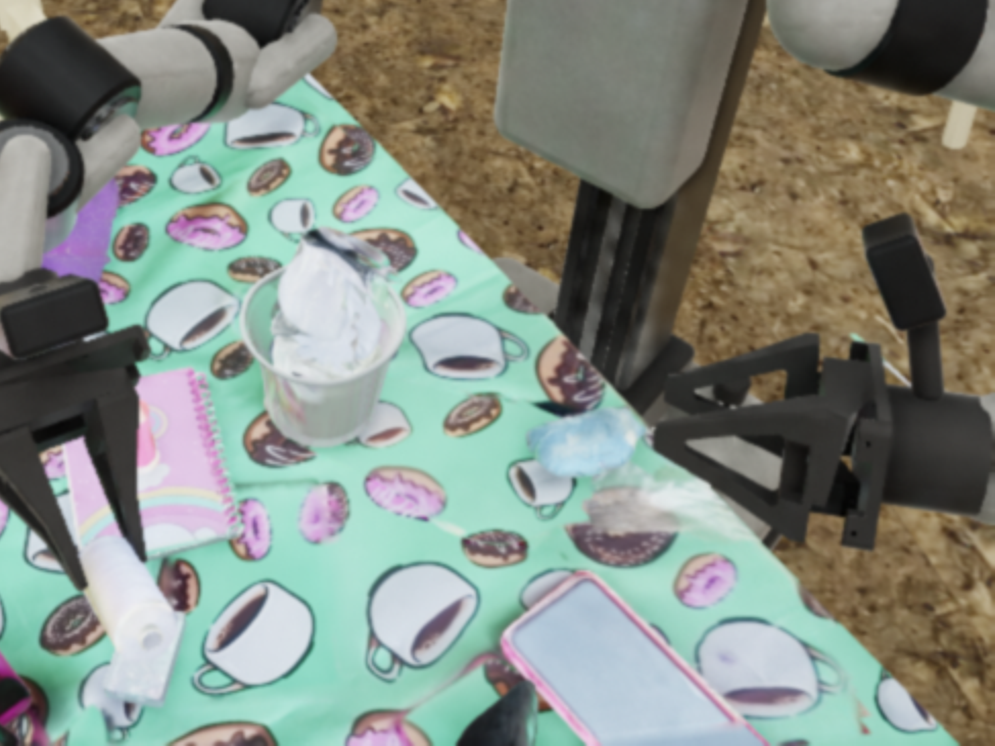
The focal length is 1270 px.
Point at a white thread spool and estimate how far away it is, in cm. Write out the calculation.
Position in the image: (115, 579)
Edge pixels: (96, 614), (153, 580)
Apparent size = sqrt((153 - 96)**2 + (614 - 580)**2) = 66 px
True size ~ 2.9 cm
Depth = focal length * true size / apparent size = 1270 * 2.9 / 66 = 55.8 cm
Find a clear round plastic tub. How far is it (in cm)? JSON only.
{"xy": [307, 415], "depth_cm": 85.7}
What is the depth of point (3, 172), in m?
0.602
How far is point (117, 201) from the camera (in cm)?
106.2
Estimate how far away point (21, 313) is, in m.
0.505
